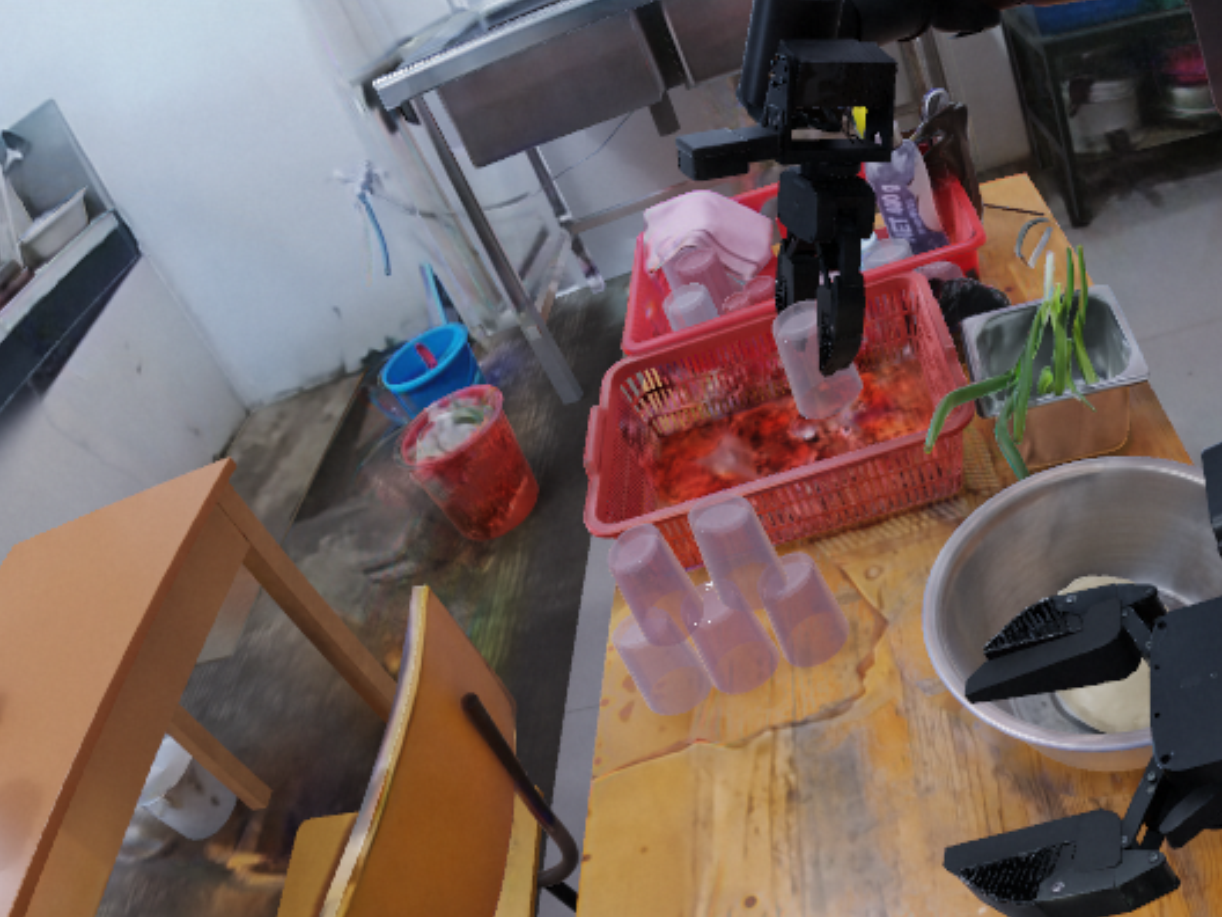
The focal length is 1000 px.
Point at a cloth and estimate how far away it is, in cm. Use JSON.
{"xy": [739, 228], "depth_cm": 132.2}
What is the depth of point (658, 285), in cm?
135.5
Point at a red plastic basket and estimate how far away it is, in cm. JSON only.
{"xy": [794, 464], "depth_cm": 108.9}
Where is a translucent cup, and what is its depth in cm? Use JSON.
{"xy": [804, 378], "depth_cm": 86.9}
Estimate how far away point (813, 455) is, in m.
1.090
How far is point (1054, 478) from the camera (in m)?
0.790
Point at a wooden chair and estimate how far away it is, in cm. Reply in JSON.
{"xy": [452, 797], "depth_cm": 71.1}
